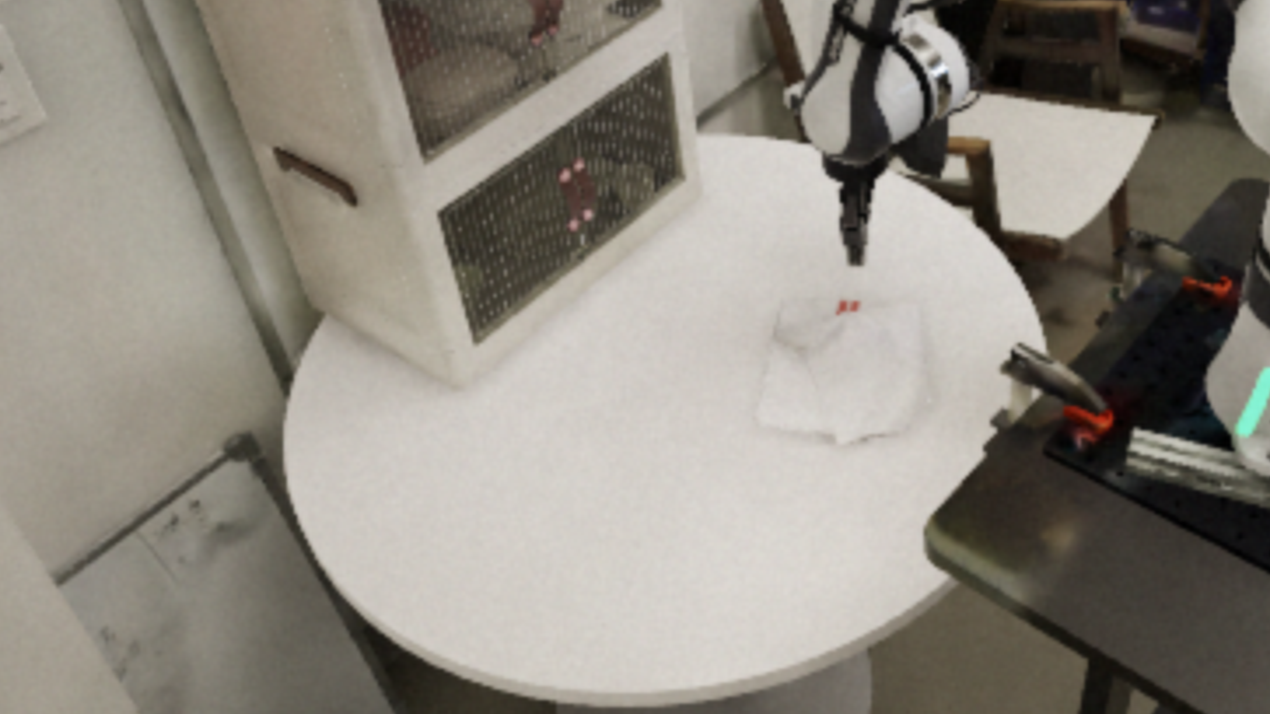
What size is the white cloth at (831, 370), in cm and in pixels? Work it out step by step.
Real size ≈ 18.7 cm
Edge pixels: (766, 368), (926, 374)
Apparent size = √((926 - 766)² + (374 - 368)²) = 160 px
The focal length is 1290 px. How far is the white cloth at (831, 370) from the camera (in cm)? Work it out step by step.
Depth = focal length · real size / apparent size = 1290 · 18.7 / 160 = 150.8 cm
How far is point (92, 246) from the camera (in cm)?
145.1
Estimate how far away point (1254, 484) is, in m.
1.003
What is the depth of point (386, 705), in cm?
200.1
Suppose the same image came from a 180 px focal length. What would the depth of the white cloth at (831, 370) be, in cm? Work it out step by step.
Depth = focal length · real size / apparent size = 180 · 18.7 / 160 = 21.0 cm
